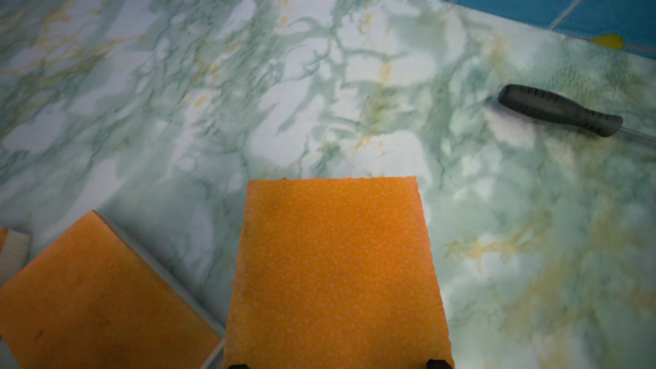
Operator: How far into the scene is the spot at pixel 531,41, counting from the camera?
Robot: ~0.246 meters.
Operator: Give the range difference of the spot at pixel 584,288 relative to the spot at pixel 409,358.
Robot: ~0.079 meters.
Operator: How much more distant from the viewpoint is the spot at pixel 150,145 than the spot at pixel 518,212?
Robot: ~0.032 meters.
Operator: Camera-to-spot at pixel 612,305 range?
Robot: ~0.154 meters.
Operator: Find the distance between the spot at pixel 26,343 and the camera.
Robot: ~0.135 meters.
